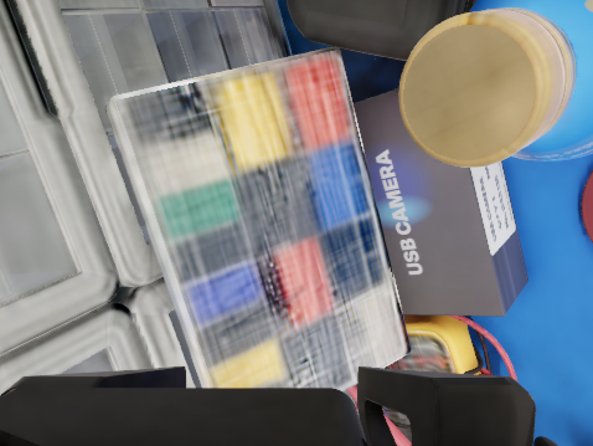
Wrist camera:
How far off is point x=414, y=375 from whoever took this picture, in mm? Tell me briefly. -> The distance from the camera to point x=414, y=375 is 110 mm.
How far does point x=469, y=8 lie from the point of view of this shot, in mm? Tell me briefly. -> Point x=469, y=8 has a depth from the camera of 254 mm.
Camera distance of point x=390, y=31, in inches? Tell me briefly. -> From where the picture was taken, point x=390, y=31 is about 9.7 in away.
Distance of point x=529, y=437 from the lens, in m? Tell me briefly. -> The camera sees point x=529, y=437 at a depth of 0.099 m.
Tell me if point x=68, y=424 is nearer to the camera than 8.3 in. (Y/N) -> Y.
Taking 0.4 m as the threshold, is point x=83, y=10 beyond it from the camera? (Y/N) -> N.
